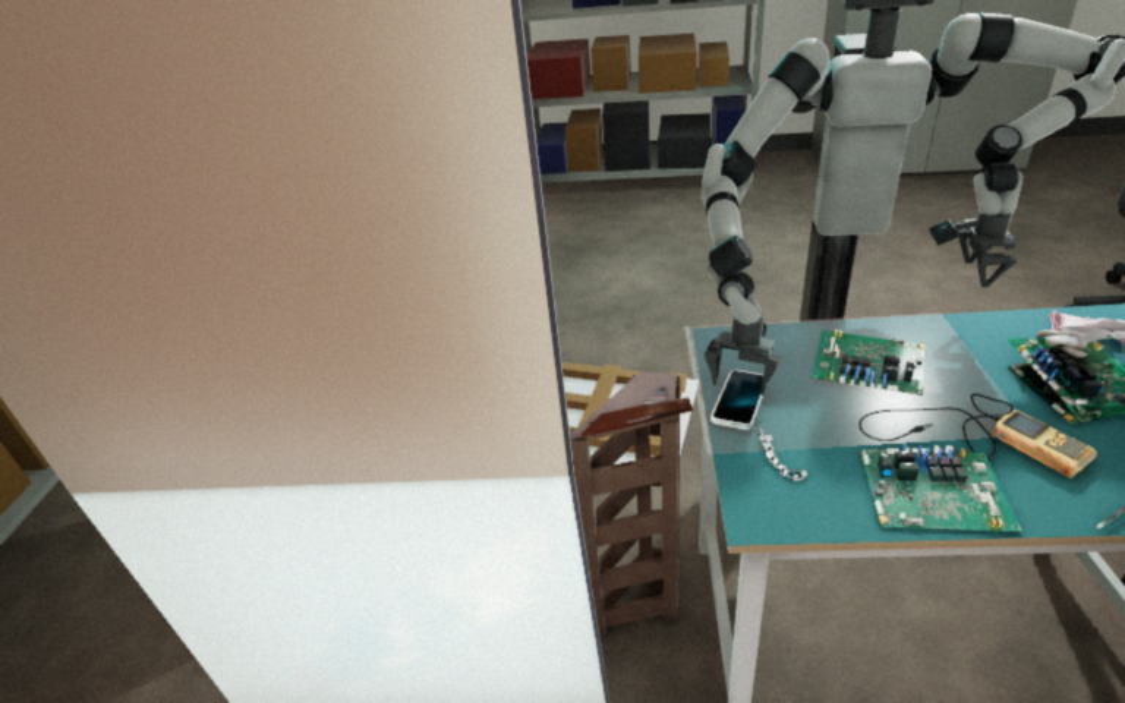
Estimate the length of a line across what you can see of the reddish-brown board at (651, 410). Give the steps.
Physical size ≈ 21.3 cm
Edge pixels: (587, 426), (690, 402)
Size in pixels = √((690 − 587)² + (426 − 402)²) = 106 px
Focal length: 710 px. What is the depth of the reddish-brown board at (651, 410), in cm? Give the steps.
Distance = focal length × physical size / size in pixels = 710 × 21.3 / 106 = 142.7 cm
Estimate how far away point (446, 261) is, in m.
0.915
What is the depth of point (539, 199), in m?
0.862
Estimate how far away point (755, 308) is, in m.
1.329
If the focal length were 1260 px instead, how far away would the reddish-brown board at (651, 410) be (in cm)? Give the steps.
Distance = focal length × physical size / size in pixels = 1260 × 21.3 / 106 = 253.2 cm
